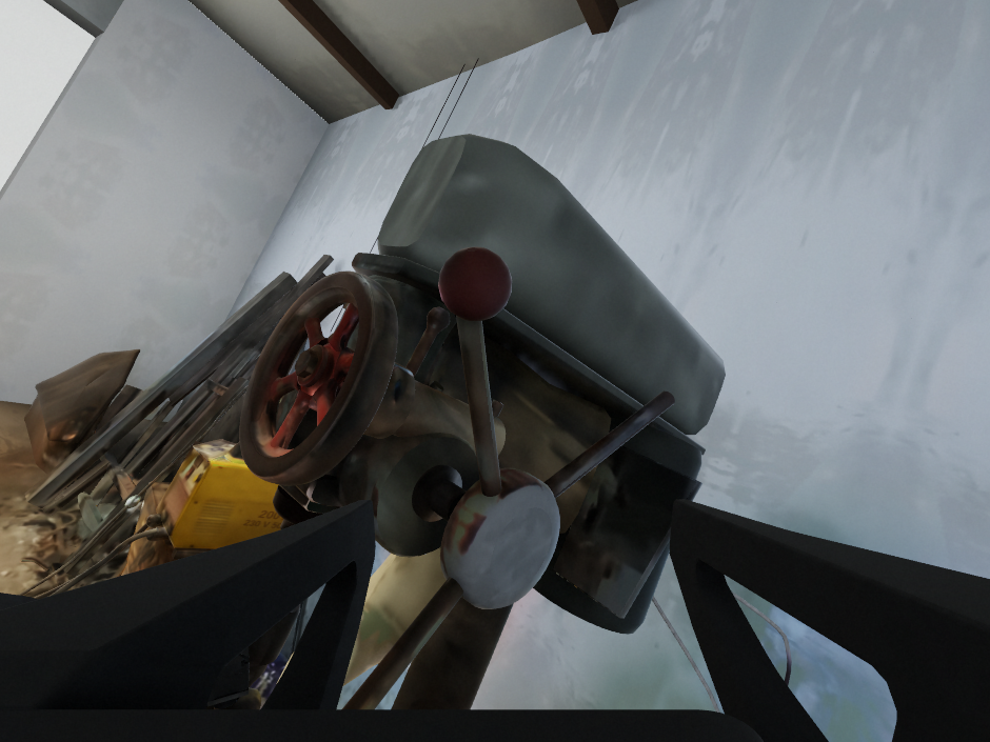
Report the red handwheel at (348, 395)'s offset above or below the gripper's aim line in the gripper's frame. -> In the tool frame, the vertical correction needed to align with the red handwheel at (348, 395) is 1.7 cm down.
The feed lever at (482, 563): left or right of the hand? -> Looks like left.
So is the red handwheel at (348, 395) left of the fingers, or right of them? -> left
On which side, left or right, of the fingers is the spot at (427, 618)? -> Left, judging by the image.
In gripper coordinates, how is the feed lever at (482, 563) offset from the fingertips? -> You'd move 1.6 cm to the left, 14.4 cm down and 17.8 cm forward.
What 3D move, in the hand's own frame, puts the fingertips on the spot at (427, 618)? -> The fingertips will meet the spot at (427, 618) after a gripper-frame move of 5.0 cm to the left, 16.6 cm down and 15.7 cm forward.
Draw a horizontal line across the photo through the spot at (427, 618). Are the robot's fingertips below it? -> No.
